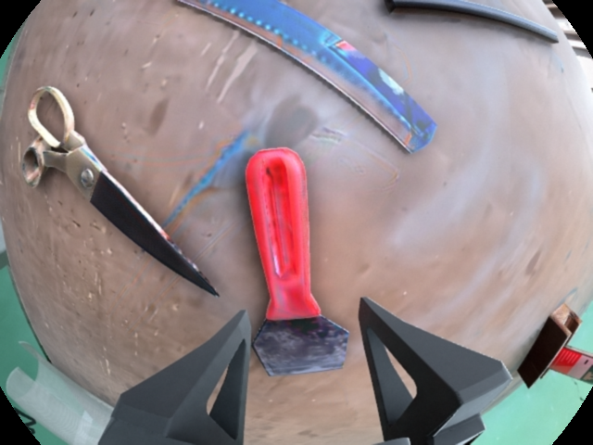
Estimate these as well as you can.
Prompt: is the red handled scraper at (306, 339) nearer to camera compared to the long flat blue strip at (317, 57)
(Y/N)
Response: N

Prompt: depth from camera for the scissors at (136, 219)
Response: Around 114 mm.

Prompt: Looking at this photo, what's the depth of the point at (171, 103)?
Response: I'd say 105 mm.

Prompt: What depth does the camera see the point at (36, 236) at?
Response: Roughly 130 mm.

Prompt: The point at (343, 105) is how far from the camera?
Response: Somewhere near 110 mm.

Prompt: Does the point at (360, 289) fall at a range of less than 200 mm from the camera? (Y/N)
Response: Y

